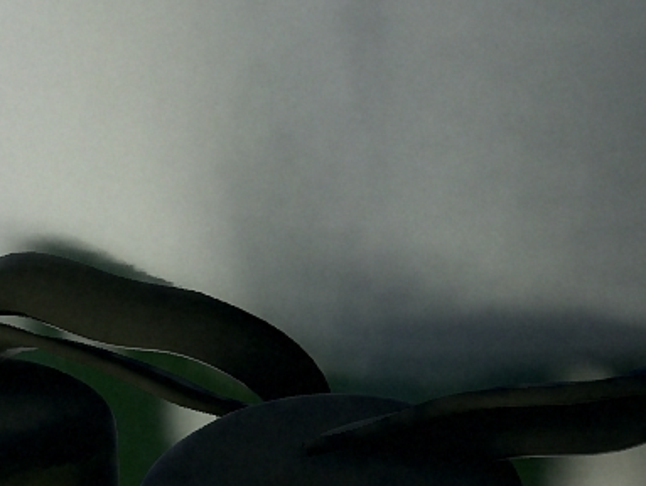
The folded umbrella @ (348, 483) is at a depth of 5.0 in.
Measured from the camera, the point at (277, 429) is 5.5 in away.
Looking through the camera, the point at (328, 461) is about 5.2 in away.
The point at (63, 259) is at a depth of 6.5 in.
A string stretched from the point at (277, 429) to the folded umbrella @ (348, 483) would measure 0.6 in.
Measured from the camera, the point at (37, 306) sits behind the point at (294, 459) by 1.2 in.
